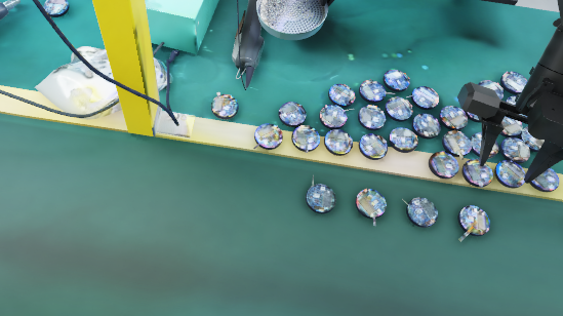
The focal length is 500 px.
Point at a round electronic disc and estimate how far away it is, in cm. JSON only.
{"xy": [369, 207], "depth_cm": 73.8}
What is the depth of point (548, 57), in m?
0.62
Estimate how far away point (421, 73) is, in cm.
88.4
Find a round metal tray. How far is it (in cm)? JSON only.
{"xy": [306, 4], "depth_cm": 85.2}
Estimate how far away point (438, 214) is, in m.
0.75
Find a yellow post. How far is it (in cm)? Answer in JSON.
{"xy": [121, 33], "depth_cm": 58.9}
